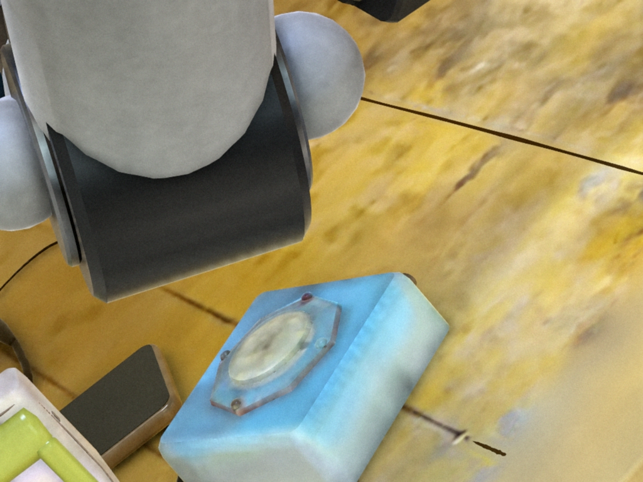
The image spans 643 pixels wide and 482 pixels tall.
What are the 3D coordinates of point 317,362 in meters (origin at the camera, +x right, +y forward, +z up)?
(-0.002, 1.060, -0.053)

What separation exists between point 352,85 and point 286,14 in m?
0.028

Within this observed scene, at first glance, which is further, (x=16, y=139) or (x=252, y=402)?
(x=252, y=402)

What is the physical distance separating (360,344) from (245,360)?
0.058 meters

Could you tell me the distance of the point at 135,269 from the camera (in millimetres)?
648

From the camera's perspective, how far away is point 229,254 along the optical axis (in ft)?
2.162

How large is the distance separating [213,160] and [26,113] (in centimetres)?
5.1

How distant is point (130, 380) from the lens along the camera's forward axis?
123.0cm

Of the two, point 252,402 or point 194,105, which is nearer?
point 194,105

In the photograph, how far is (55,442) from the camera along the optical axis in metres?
1.014

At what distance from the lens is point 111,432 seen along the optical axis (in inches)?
47.21

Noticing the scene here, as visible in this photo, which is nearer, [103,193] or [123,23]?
[123,23]

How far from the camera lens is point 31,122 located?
637mm

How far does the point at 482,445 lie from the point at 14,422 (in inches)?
7.62

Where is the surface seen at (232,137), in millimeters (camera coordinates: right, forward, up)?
(-23, 630, 27)

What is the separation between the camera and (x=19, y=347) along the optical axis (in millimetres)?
1365

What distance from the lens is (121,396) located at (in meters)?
1.222
